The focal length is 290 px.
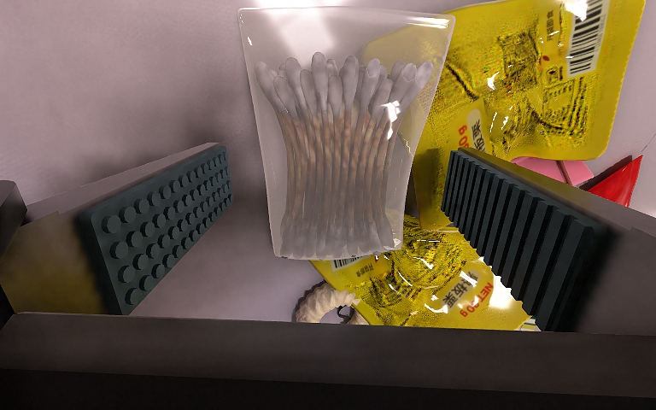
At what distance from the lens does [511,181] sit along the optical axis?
0.214 ft

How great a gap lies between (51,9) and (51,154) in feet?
0.160

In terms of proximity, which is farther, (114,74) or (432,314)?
(432,314)

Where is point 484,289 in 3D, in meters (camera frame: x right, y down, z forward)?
(0.079, 0.043, 0.144)

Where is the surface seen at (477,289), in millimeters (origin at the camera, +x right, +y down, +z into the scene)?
(75, 42, 144)

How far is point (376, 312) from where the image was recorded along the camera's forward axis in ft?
0.505

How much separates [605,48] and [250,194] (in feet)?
0.533

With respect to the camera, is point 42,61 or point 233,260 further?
point 233,260

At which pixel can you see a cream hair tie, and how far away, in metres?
(317, 305), 0.151 metres

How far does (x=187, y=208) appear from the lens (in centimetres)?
7.6

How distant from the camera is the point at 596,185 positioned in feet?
0.531

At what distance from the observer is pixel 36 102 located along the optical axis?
0.100 metres

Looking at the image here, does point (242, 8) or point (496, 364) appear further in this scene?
point (242, 8)

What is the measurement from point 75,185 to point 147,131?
0.121ft

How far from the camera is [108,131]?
108 millimetres

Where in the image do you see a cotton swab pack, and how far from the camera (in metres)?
(303, 62), 0.092 metres

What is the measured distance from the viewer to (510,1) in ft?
0.373

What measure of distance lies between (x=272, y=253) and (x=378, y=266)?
0.054m

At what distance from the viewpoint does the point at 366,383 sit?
1.9 cm
